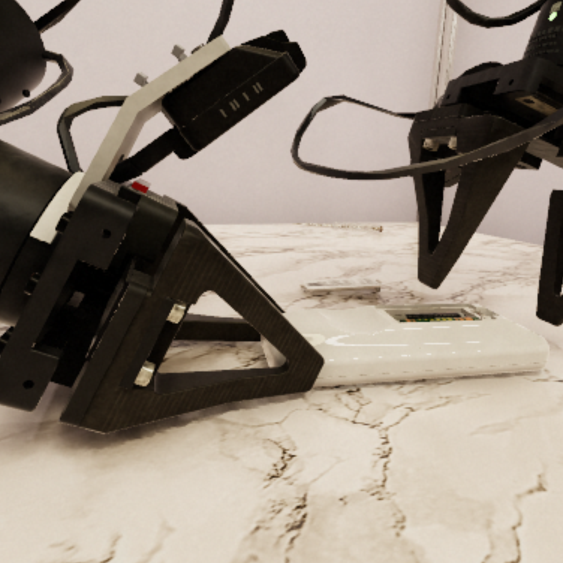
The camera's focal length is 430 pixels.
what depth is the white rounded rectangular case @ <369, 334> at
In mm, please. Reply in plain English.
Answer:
Approximately 186 millimetres.
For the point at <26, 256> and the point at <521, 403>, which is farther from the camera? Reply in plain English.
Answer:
The point at <521, 403>, by depth.
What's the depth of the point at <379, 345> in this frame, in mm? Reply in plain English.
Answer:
Around 185 millimetres.
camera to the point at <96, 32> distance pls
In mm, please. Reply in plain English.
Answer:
Estimated at 541 millimetres.
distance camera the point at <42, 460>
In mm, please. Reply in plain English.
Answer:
Roughly 137 millimetres.
